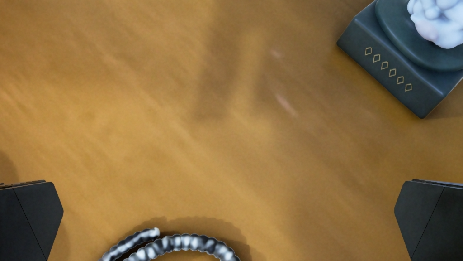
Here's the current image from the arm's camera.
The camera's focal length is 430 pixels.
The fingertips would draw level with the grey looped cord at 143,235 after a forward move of 72 mm.
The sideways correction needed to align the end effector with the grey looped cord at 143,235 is 47 mm left.
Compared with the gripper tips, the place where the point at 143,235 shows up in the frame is lower.
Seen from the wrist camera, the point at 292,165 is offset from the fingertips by 40 mm right.
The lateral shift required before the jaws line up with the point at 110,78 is 78 mm left.
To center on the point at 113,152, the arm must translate left.
